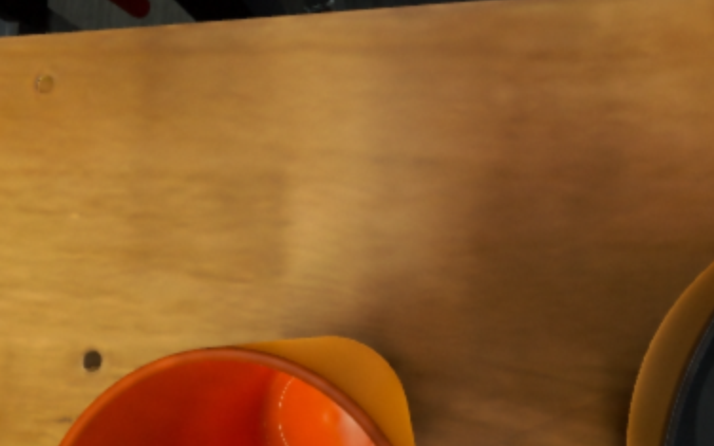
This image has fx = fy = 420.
Input: What's the camera's distance to the surface at (479, 255) in inches?
Output: It's roughly 6.2 inches from the lens.
Input: Please tell me the depth of the surface at (56, 183) as seen from the camera. Report lengths in inches.
Output: Its depth is about 8.0 inches.
Input: Is the surface at (181, 183) set back farther from the camera than the surface at (443, 278)?
Output: Yes
